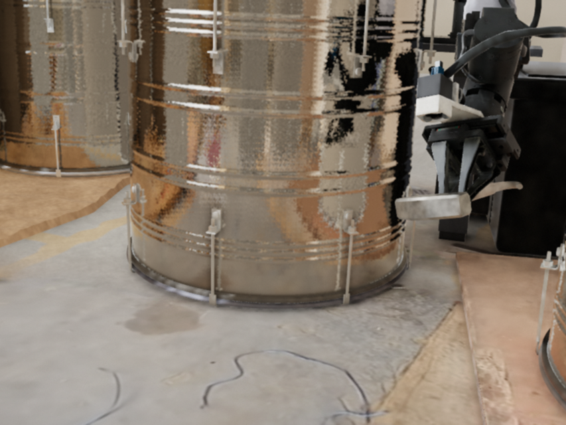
Between the silver hammer at (417, 207) and the surface at (202, 259), the more distant from the lens is the surface at (202, 259).
Measured from the camera, the farther of the surface at (56, 38) and the surface at (535, 250) is the surface at (56, 38).
Weighing the surface at (553, 277) against the surface at (263, 87) for camera distance, the nearer is the surface at (263, 87).
From the camera's viewpoint, the farther of the surface at (527, 181) and the surface at (319, 299) is the surface at (527, 181).
The silver hammer at (417, 207) lies at a distance from the surface at (202, 259) of about 350 mm.
The estimated distance from the surface at (56, 38) to the surface at (535, 250) is 1051 mm.
